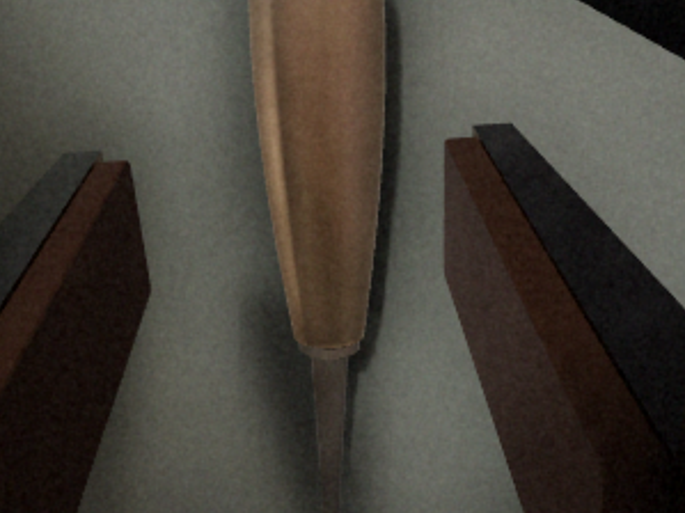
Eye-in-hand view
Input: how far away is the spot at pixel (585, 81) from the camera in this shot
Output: about 4.9in
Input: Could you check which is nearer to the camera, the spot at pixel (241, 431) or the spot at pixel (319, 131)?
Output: the spot at pixel (319, 131)
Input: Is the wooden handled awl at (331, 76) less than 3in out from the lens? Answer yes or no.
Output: no
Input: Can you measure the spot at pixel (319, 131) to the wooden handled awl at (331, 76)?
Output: about 0.3in
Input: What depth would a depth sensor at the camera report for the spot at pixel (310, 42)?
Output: about 4.1in
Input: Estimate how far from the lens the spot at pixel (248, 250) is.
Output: about 5.0in
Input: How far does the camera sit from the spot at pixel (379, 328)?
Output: about 5.2in
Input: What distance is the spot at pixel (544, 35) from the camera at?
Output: about 4.8in
